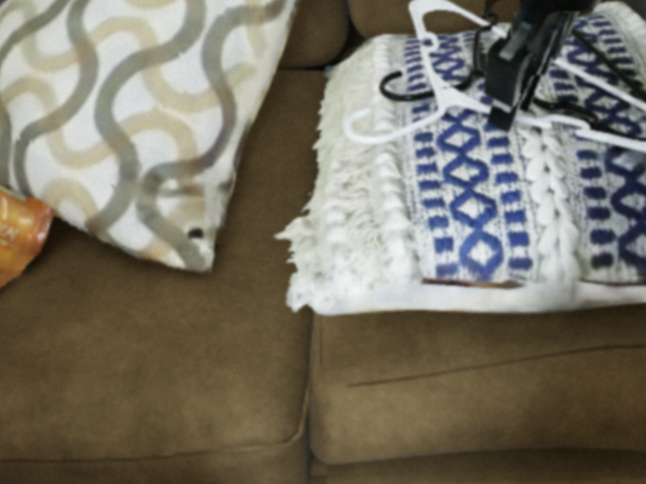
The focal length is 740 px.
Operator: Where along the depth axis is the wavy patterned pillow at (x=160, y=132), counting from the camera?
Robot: around 0.798 metres
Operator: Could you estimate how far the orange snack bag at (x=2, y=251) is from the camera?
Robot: around 0.841 metres
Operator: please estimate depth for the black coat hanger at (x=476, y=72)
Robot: around 0.715 metres
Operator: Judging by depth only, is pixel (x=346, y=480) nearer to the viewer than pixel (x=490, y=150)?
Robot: no
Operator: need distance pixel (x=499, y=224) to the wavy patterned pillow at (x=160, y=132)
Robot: around 0.393 metres
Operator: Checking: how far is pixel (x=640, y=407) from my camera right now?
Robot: around 0.628 metres
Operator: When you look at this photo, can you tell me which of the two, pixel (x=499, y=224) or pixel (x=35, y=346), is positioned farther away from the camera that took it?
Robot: pixel (x=35, y=346)
